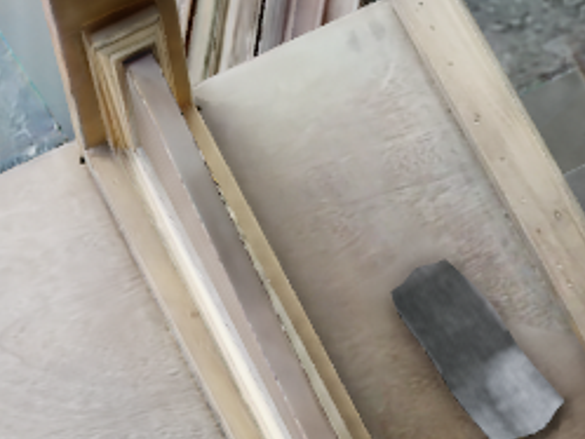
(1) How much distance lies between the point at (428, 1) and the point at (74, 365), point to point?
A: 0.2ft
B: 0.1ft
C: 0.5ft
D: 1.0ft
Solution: D: 1.0ft
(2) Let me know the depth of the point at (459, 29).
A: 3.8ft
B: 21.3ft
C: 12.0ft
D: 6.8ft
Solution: D: 6.8ft
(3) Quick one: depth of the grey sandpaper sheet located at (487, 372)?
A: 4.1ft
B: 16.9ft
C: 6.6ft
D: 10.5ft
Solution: C: 6.6ft
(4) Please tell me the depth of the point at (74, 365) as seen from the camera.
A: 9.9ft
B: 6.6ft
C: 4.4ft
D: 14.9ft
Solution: B: 6.6ft
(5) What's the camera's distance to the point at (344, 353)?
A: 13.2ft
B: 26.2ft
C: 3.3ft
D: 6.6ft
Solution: D: 6.6ft
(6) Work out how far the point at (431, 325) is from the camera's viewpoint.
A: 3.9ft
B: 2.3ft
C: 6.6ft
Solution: C: 6.6ft
